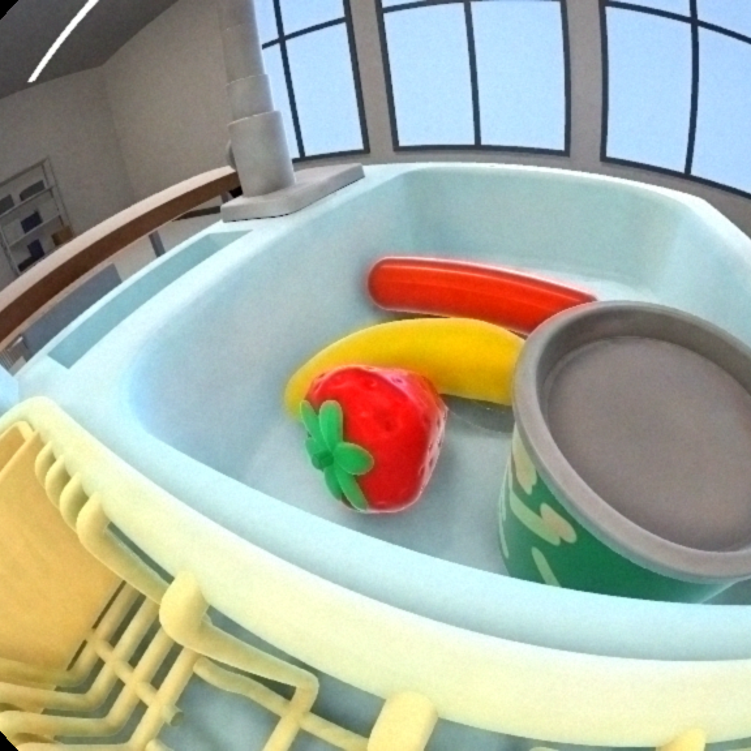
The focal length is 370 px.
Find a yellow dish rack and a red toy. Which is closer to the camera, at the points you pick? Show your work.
Yellow dish rack: pixel (20, 531), depth ≈ 4.1 cm
Red toy: pixel (353, 423), depth ≈ 8.0 cm
Depths: 4.1 < 8.0
Closer to the camera: yellow dish rack
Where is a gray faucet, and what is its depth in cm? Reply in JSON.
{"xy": [244, 67], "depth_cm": 11.6}
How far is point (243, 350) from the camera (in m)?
0.113
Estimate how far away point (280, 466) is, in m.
0.119
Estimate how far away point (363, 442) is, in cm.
7.8
